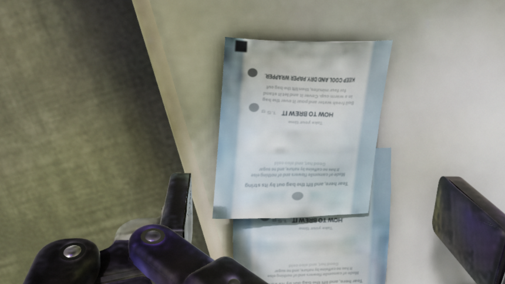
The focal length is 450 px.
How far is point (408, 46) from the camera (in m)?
0.18
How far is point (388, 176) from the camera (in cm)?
19.0
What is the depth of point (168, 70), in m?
0.18
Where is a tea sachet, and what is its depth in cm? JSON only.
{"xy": [321, 112], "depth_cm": 17.9}
